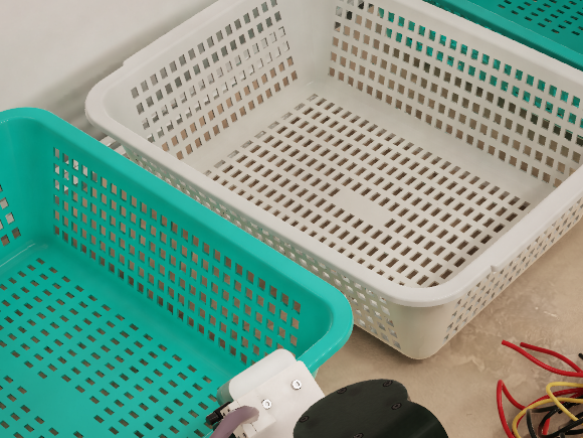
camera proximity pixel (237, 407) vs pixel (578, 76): pixel (237, 407)
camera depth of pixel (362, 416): 0.649 m
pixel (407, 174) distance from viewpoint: 1.133 m
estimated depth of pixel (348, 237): 1.084 m
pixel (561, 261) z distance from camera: 1.061 m
